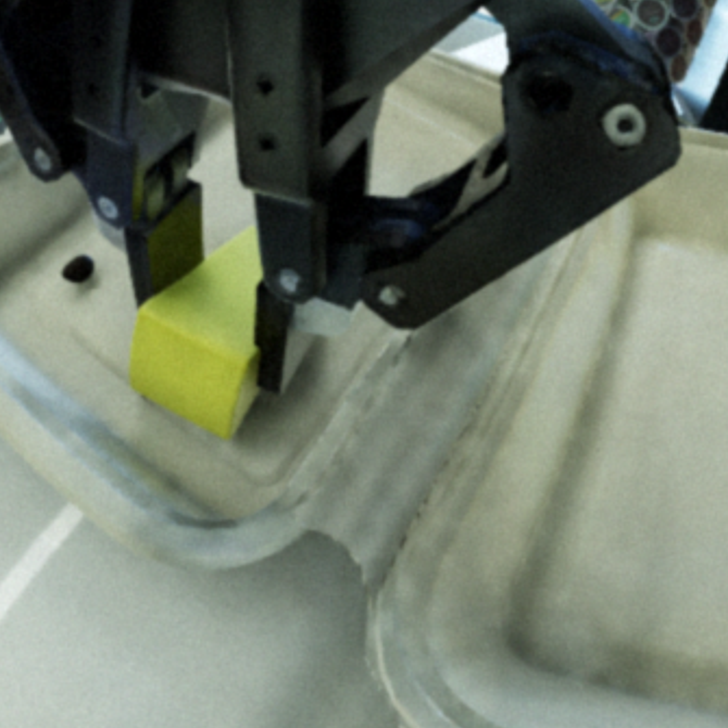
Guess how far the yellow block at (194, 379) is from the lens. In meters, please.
0.122 m from the camera.
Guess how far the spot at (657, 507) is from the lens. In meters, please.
0.117 m from the camera.
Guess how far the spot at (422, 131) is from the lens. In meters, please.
0.219 m from the camera.
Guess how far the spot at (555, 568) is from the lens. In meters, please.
0.114 m from the camera.
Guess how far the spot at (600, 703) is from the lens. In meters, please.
0.081 m from the camera.
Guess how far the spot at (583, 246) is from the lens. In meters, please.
0.143 m from the camera.
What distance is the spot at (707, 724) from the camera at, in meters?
It's about 0.073 m away.
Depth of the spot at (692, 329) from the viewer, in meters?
Its depth is about 0.159 m.
